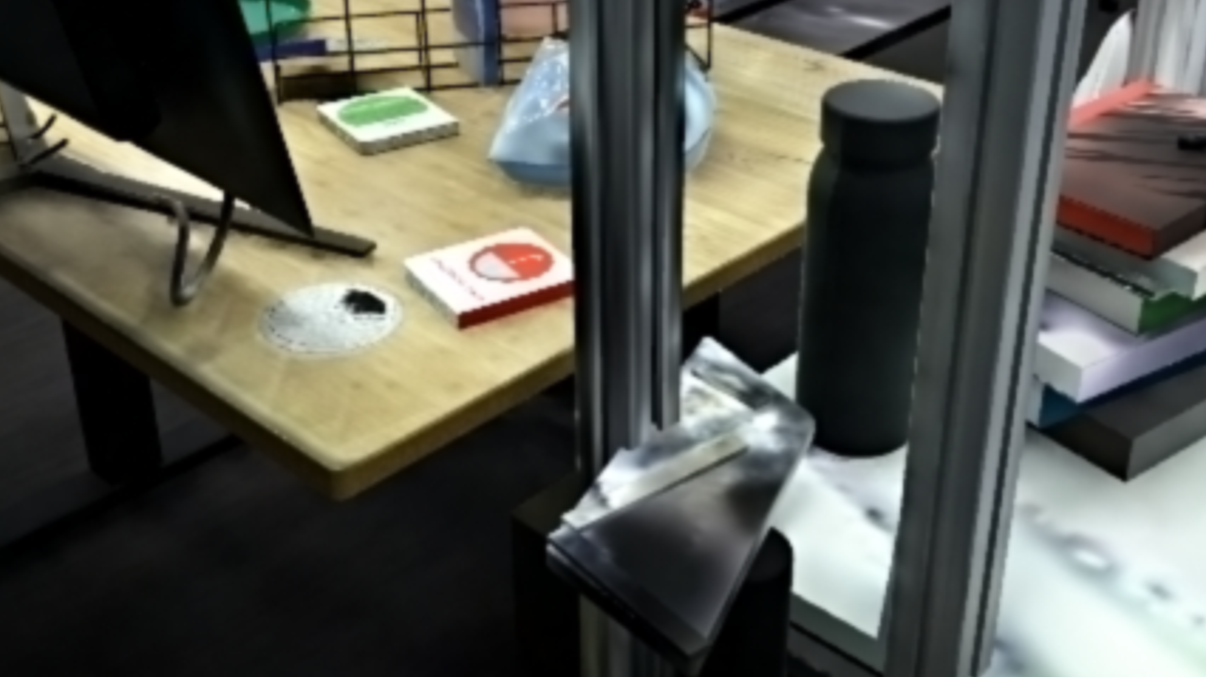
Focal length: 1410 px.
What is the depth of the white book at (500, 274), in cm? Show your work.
Real size: about 10.2 cm
Opposite edges: (424, 297), (565, 256)
Apparent size = sqrt((565 - 424)^2 + (297 - 256)^2) = 147 px
Depth = focal length * real size / apparent size = 1410 * 10.2 / 147 = 97.8 cm
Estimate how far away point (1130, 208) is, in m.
0.830
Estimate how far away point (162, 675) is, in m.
1.665
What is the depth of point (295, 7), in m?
1.511
